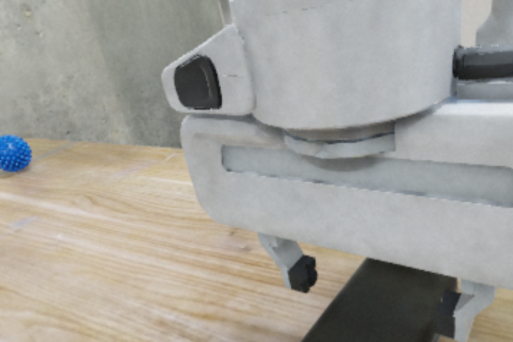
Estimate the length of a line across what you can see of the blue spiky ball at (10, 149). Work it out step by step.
Physical size ~ 6.5 cm
Opposite edges: (10, 134), (10, 171)
Size in the image = 171 - 134 = 37 px
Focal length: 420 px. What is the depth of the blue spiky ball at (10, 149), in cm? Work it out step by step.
Depth = focal length * physical size / size in the image = 420 * 6.5 / 37 = 73.8 cm
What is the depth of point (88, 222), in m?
0.50
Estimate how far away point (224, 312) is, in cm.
31.7
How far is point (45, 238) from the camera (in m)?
0.48
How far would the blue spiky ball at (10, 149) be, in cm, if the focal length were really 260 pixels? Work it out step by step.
Depth = focal length * physical size / size in the image = 260 * 6.5 / 37 = 45.7 cm
